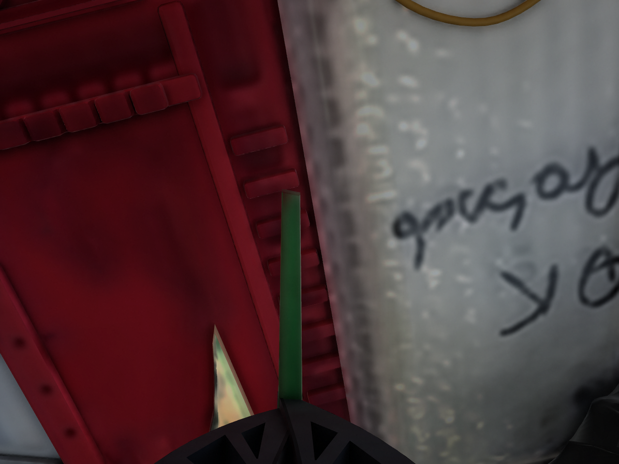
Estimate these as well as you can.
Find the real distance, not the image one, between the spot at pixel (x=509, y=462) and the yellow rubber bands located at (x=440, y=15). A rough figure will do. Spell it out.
Fourteen centimetres.
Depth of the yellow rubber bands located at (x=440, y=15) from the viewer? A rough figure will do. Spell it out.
Twelve centimetres.
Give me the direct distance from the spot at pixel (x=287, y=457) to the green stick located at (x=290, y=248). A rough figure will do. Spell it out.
Four centimetres.
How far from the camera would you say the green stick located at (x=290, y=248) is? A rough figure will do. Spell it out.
Ten centimetres.
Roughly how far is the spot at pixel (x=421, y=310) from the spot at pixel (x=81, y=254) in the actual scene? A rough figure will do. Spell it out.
Nine centimetres.
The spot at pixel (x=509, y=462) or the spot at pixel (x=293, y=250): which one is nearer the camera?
The spot at pixel (x=293, y=250).
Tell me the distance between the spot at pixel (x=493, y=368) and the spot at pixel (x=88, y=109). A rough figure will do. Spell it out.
Thirteen centimetres.
